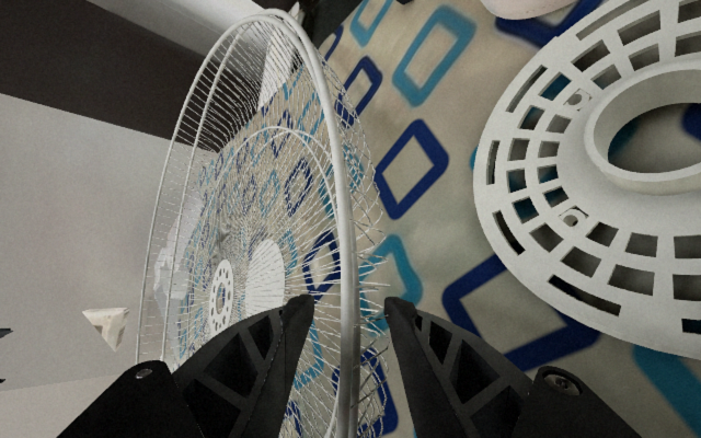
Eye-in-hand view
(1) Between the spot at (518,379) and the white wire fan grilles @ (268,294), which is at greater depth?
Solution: The white wire fan grilles @ (268,294).
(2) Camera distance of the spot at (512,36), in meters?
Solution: It's 0.134 meters away.
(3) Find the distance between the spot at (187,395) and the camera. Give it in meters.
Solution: The camera is 0.058 meters from the spot at (187,395).
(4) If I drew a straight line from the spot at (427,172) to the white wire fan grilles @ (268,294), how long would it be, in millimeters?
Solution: My estimate is 204 millimeters.
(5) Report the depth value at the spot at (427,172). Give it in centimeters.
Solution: 15.9 centimeters or so.
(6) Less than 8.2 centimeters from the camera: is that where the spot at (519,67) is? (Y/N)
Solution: N
